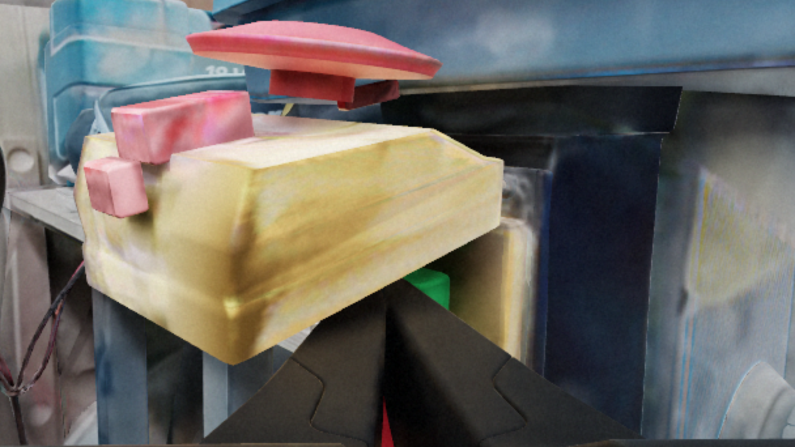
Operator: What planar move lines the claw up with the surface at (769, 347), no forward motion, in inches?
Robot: 5.3 inches to the right and 2.4 inches down.
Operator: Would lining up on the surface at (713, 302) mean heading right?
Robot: Yes.
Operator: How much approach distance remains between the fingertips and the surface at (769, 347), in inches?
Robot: 3.1 inches.
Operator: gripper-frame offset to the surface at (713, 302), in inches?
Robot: 3.6 inches to the right, 1.0 inches down and 1.8 inches forward.
